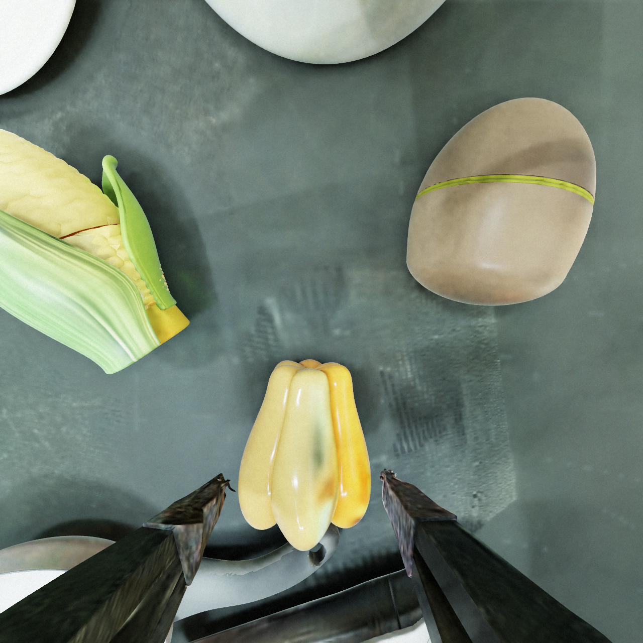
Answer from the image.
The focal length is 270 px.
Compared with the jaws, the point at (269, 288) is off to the left.
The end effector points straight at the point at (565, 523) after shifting 13.7 cm to the right and 5.5 cm down.
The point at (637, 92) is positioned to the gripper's right.
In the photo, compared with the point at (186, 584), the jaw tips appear higher.
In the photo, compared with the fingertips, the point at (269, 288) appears higher.
